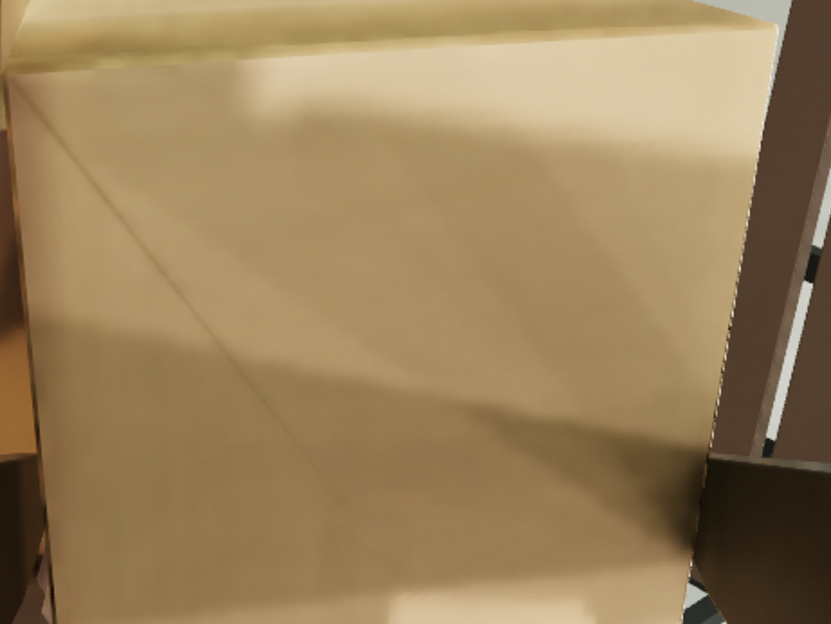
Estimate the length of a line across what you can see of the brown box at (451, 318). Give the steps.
Physical size ~ 8.2 cm
Endpoints: (23, 318), (731, 318)
Apparent size = 731 - 23 = 708 px
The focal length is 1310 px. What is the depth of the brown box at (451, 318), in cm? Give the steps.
Depth = focal length * physical size / apparent size = 1310 * 8.2 / 708 = 15.2 cm
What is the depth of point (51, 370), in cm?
13.6
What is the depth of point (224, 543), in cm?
15.0
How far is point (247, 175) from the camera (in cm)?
13.3
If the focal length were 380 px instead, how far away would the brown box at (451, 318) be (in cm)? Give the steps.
Depth = focal length * physical size / apparent size = 380 * 8.2 / 708 = 4.4 cm
